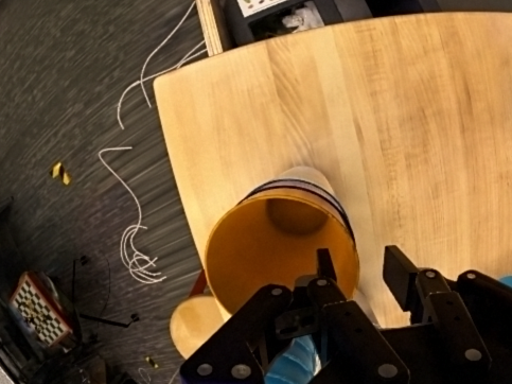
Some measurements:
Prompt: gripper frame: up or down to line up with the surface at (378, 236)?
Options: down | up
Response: down

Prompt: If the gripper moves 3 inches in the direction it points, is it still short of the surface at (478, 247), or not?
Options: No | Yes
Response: Yes

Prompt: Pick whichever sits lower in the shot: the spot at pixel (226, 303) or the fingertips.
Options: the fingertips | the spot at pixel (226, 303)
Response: the spot at pixel (226, 303)

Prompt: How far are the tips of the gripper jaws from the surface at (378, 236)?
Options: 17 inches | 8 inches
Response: 8 inches

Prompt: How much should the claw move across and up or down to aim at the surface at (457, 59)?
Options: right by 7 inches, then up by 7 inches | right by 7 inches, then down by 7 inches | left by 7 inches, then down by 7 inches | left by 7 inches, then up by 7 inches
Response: right by 7 inches, then up by 7 inches

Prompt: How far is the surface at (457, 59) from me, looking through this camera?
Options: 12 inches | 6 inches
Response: 12 inches

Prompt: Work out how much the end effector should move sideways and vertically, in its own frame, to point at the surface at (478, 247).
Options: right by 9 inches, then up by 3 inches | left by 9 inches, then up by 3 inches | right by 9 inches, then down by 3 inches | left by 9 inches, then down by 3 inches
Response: right by 9 inches, then down by 3 inches

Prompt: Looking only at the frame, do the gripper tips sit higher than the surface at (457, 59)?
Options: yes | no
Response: no

